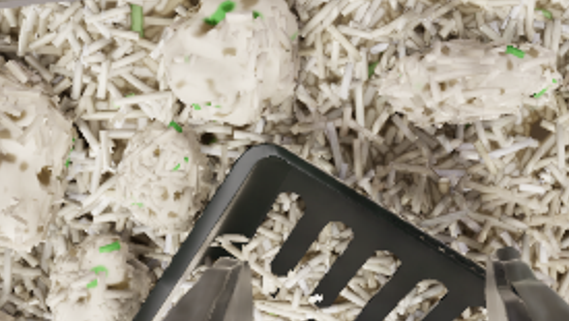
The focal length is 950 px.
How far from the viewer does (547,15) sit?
0.660 ft

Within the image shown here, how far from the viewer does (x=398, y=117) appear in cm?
20.5

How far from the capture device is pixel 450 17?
20.1 cm

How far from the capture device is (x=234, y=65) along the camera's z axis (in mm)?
190

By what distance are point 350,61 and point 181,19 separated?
3.6cm

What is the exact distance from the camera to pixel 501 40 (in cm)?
19.8

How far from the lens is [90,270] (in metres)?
0.211

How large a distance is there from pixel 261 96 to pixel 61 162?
46 millimetres

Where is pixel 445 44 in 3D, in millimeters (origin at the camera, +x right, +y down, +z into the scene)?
(34, -24, 197)

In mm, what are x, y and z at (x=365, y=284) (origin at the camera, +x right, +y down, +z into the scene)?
(19, 29, 220)

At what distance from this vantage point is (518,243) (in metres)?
0.215

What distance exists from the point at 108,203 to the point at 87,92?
0.026m

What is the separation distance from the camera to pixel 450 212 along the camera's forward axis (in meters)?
0.212

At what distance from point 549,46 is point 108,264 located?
0.105 metres
